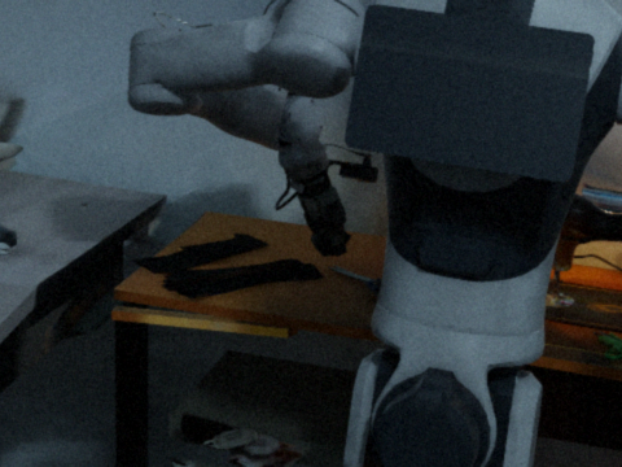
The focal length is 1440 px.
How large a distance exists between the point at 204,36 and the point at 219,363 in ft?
2.875

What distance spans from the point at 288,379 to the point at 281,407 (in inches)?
4.48

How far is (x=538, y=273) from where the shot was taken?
1836 millimetres

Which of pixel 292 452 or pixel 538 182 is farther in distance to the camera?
pixel 292 452

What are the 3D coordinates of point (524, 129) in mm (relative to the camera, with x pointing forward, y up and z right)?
(1661, 120, 246)

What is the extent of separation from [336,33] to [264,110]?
1.317ft

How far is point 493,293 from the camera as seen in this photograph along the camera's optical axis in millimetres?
1812

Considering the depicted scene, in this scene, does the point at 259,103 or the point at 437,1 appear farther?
the point at 259,103

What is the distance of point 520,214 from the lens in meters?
1.769

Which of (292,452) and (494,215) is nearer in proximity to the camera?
(494,215)

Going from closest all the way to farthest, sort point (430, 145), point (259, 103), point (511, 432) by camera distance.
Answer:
point (430, 145), point (511, 432), point (259, 103)

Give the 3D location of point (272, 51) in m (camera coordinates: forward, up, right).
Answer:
(1.869, 0.236, -0.049)

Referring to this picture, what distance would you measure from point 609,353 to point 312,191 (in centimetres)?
54.5

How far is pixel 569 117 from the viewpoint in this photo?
164.7 cm

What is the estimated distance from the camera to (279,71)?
189.1 centimetres

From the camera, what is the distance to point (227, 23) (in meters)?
1.975

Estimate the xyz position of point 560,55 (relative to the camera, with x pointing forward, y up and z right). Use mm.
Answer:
(1650, 205, 286)

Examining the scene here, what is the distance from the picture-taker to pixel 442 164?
5.716 ft

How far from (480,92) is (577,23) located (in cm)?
15.6

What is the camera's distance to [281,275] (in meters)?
2.471

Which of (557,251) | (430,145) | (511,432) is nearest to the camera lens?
(430,145)

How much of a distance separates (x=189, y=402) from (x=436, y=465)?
0.875 meters

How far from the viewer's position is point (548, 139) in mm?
1653
